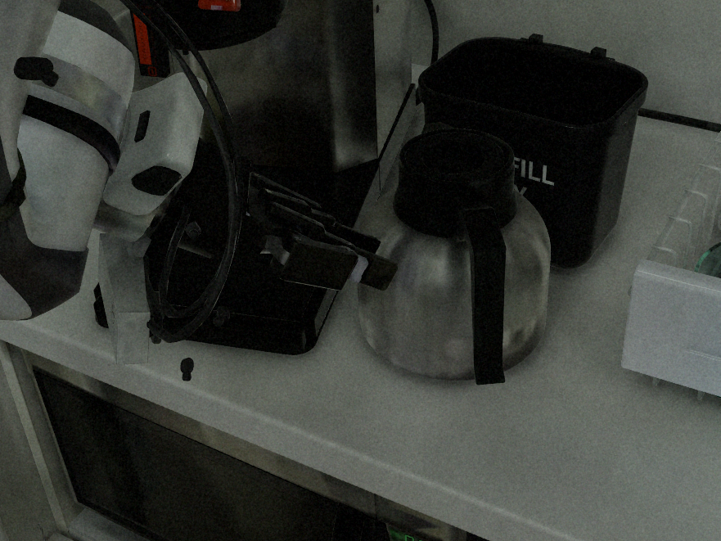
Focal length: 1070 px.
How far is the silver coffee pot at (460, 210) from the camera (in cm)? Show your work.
True span ≈ 20.9 cm
Edges: (444, 380), (463, 128)
Span in the image = √((463 − 444)² + (380 − 128)²) = 253 px
Depth = focal length × true span / span in the image = 1070 × 20.9 / 253 = 88.4 cm
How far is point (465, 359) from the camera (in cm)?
88.0
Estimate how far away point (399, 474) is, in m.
0.830
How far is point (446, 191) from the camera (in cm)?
82.6
